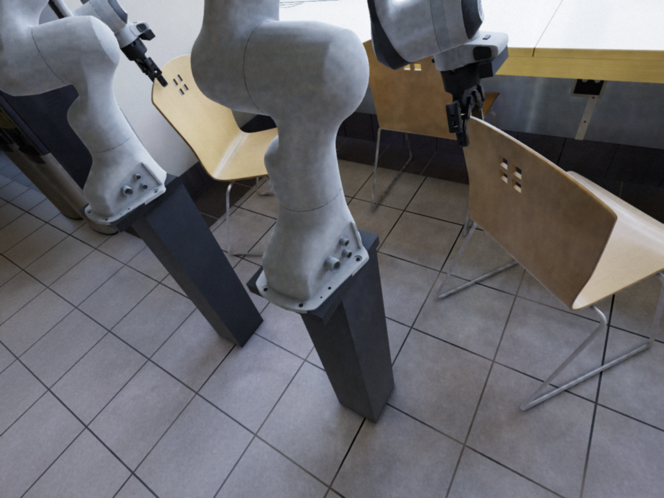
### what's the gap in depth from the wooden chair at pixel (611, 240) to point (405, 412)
22.9cm

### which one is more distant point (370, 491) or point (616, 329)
Point (616, 329)

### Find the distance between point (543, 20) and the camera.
129.9cm

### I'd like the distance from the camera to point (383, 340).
97.8cm

